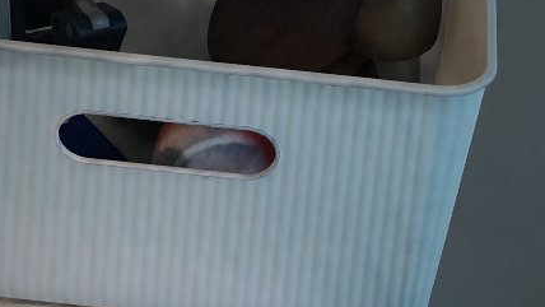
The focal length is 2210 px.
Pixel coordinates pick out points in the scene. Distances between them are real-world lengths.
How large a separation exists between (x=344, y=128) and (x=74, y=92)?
124mm

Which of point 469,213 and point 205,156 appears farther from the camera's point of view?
point 469,213

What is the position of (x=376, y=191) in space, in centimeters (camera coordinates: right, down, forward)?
(4.9, 1.8, 103.8)

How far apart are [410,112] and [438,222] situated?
7.0 centimetres

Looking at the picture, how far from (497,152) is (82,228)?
0.675m

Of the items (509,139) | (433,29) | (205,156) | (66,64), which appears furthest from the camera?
(509,139)

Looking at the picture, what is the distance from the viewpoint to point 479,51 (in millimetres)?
1051

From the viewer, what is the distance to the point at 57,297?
3.582 feet

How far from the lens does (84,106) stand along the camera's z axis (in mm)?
1015

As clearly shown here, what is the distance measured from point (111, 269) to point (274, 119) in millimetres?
125

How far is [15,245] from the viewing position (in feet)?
3.516

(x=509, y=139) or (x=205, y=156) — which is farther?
(x=509, y=139)

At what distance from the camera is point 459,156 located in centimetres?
103.1

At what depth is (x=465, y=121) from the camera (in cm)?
101.7

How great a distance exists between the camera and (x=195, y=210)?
105.1cm

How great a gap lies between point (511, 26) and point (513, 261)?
0.665 feet

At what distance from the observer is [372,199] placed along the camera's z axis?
104.1 centimetres

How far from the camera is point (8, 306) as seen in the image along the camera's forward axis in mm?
1094

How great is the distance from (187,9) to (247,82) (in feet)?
1.073

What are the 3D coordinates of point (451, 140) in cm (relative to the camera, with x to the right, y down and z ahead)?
(8.3, -0.6, 102.1)

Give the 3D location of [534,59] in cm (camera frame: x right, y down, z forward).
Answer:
(19.2, -6.9, 162.0)

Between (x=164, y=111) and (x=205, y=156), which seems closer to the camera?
(x=164, y=111)

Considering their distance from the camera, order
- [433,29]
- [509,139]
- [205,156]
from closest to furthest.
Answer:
[205,156] → [433,29] → [509,139]
